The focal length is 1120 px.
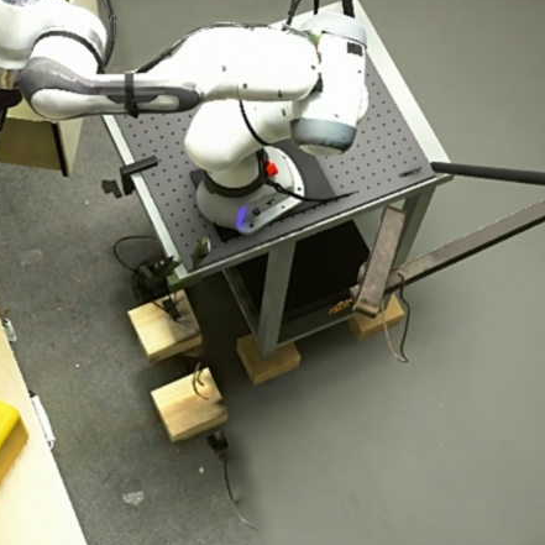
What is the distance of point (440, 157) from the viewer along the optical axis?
7.993 feet

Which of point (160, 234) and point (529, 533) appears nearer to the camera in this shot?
point (160, 234)

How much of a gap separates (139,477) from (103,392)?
26.2 centimetres

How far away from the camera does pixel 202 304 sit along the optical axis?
10.576ft

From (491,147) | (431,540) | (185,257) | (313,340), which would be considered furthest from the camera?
(491,147)

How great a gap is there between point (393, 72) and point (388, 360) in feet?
3.196

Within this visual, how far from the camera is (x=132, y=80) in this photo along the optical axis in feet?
5.284

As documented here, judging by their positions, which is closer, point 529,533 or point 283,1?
point 529,533

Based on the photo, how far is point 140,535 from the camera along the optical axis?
2.943m

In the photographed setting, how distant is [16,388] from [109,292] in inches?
41.81

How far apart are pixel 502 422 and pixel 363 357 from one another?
43.5 centimetres

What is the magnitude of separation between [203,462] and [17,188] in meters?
0.993

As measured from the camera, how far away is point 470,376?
3.189m

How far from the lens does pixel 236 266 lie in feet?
9.830

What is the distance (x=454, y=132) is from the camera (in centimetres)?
351.9

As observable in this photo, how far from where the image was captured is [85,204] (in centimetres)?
332.8

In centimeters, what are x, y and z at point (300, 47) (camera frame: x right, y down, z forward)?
(4.2, -32.5, 163.0)

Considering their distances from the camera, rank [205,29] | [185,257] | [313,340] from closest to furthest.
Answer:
1. [205,29]
2. [185,257]
3. [313,340]

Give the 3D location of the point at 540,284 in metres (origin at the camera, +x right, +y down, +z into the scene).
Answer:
(0.807, 0.037, 3.323)

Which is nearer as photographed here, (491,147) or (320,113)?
(320,113)

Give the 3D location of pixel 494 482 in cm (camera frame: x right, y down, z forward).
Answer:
(62.0, 58.6, 306.4)

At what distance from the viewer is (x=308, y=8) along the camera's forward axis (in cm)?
367.3

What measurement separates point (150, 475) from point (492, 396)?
994mm
